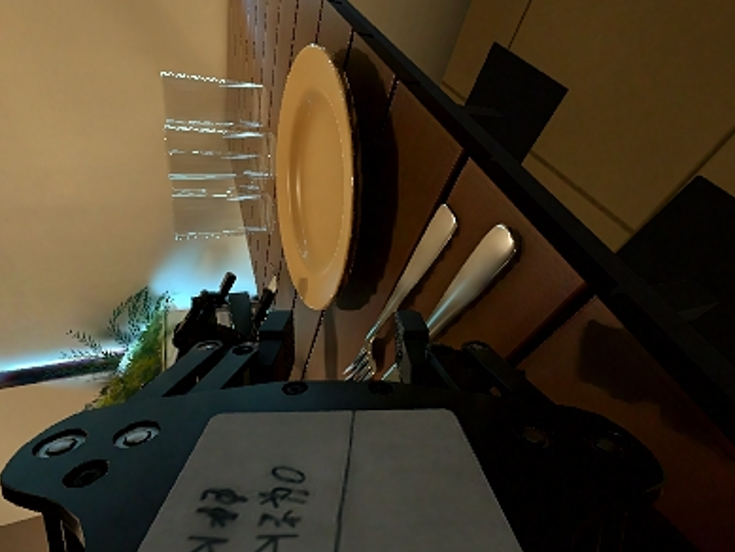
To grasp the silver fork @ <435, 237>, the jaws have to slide right.
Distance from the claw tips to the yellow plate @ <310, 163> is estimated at eleven inches.
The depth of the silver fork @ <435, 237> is eight inches.
